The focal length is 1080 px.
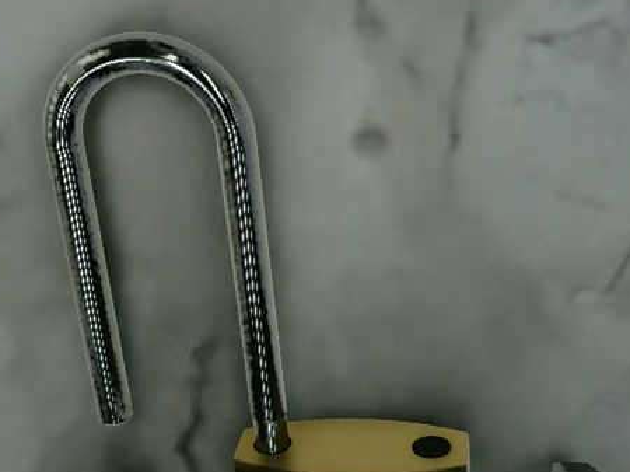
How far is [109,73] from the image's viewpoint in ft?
0.399

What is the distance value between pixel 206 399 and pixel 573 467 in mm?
50

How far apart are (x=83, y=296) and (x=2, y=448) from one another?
0.033 m

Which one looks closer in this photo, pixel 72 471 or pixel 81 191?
pixel 81 191

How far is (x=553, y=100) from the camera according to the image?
0.127 m

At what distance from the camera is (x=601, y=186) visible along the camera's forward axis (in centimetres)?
13.1

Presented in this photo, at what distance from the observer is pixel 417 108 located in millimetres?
129

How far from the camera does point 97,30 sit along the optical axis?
4.99 inches

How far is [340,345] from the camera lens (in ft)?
0.466

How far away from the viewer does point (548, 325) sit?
0.139 m

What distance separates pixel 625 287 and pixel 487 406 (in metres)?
0.024

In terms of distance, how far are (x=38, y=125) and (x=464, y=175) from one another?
0.052m

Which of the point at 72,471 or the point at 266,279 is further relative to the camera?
the point at 72,471

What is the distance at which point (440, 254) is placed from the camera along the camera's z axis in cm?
13.6

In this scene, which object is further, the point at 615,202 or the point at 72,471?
the point at 72,471

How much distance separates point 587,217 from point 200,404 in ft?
0.187

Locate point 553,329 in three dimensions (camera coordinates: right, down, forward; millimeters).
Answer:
(31, 12, 139)

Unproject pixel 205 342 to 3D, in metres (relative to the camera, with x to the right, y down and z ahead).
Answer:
(-0.015, 0.014, 0.143)

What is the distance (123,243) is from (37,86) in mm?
22

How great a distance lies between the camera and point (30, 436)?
0.493 feet

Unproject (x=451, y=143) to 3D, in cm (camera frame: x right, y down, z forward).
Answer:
(1.6, -1.1, 13.0)
